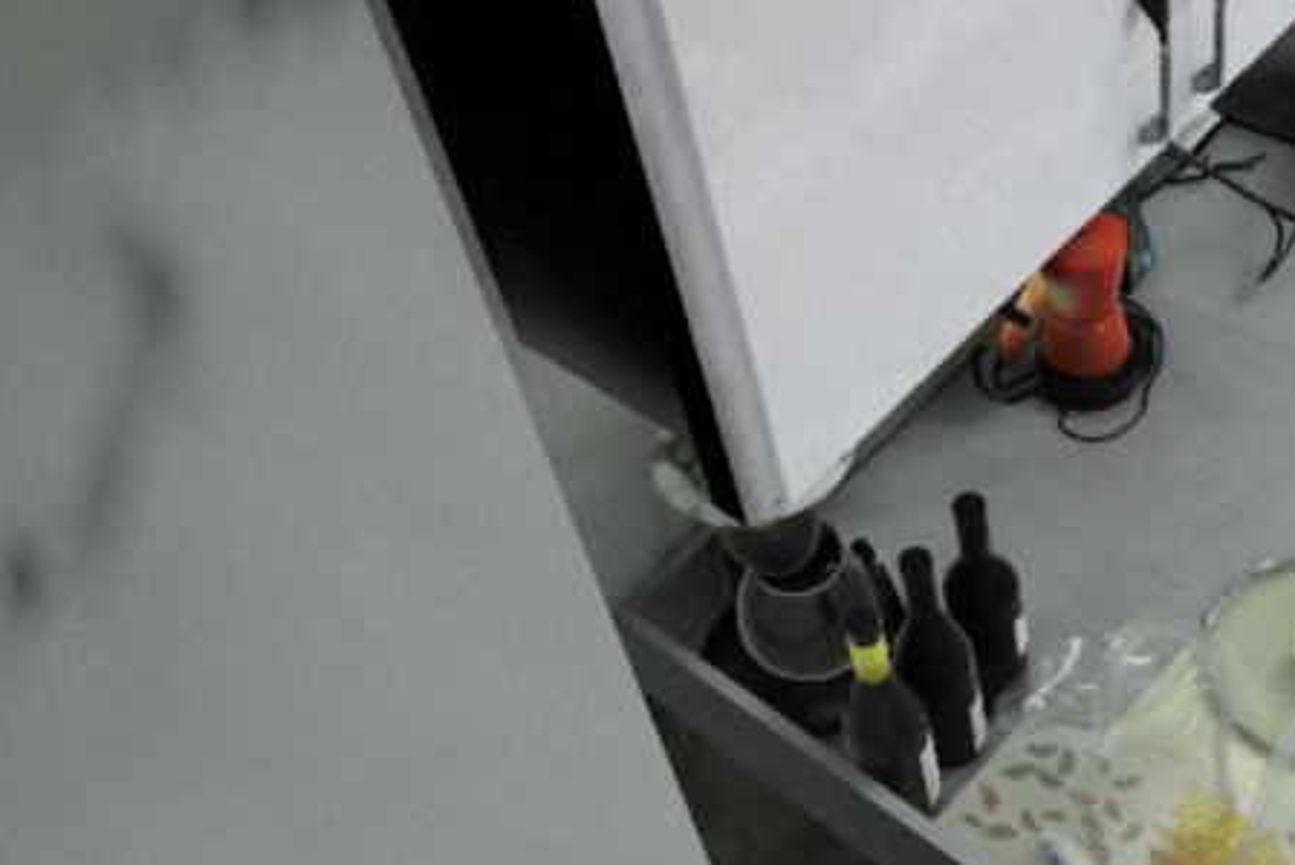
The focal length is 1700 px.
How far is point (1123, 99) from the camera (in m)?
1.453
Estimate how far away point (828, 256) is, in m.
1.233
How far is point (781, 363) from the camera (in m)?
1.245
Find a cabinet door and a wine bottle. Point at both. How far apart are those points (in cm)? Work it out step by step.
Cabinet door: pixel (874, 36), depth ≈ 117.0 cm
Wine bottle: pixel (885, 718), depth ≈ 154.1 cm
Gap in the image plane ≈ 54.9 cm
Depth gap = 154.1 - 117.0 = 37.1 cm
Straight-line distance = √(gap in the image plane² + depth gap²) = √(54.9² + 37.1²) = 66.3 cm
